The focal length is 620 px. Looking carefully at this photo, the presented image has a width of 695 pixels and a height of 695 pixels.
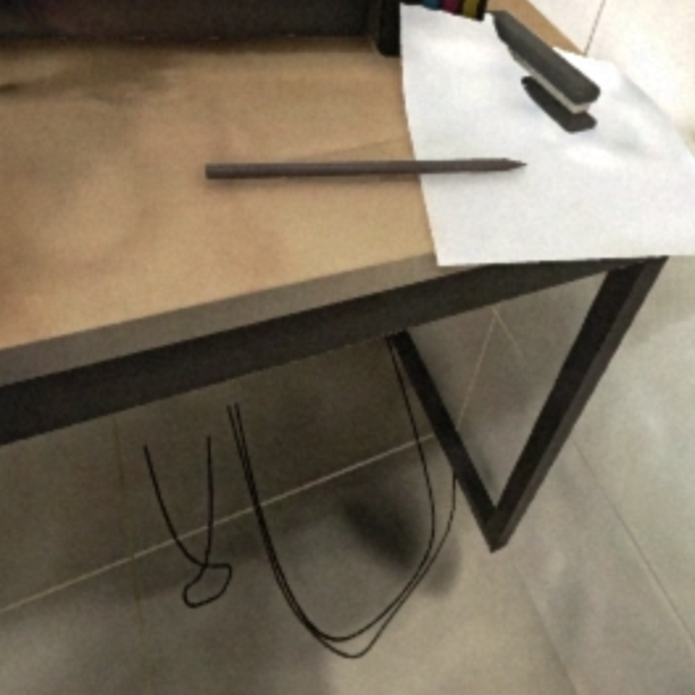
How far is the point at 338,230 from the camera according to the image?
338 mm

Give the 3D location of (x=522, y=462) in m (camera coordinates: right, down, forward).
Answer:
(0.225, 0.139, 0.789)

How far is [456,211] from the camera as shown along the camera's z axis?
34.6cm

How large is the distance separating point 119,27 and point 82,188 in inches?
5.65

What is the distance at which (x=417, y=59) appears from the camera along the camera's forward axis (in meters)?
0.41

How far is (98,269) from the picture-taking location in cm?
32.0

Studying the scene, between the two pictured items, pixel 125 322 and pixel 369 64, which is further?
pixel 369 64

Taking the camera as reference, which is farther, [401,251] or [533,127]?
[533,127]

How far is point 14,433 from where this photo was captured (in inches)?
14.04

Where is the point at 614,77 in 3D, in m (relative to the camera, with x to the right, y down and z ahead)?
(0.219, -0.221, 0.445)

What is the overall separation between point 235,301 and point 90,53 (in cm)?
22.1

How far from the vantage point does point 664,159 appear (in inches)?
15.14

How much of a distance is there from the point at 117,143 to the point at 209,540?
0.73 m

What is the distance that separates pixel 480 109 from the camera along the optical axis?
15.90 inches

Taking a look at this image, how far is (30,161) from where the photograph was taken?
1.179 ft

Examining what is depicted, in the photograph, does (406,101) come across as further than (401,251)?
Yes

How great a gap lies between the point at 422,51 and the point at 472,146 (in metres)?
0.09
